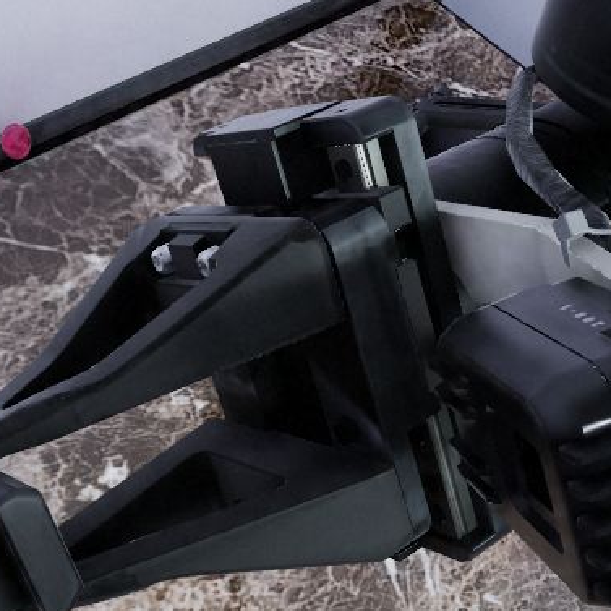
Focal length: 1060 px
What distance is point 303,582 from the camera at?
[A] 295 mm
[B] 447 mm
B

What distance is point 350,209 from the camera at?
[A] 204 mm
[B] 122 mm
A

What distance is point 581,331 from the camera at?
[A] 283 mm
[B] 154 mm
B

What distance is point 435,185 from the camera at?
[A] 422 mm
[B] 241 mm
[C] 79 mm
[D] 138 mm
B

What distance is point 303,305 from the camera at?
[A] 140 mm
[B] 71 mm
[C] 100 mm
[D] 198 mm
D

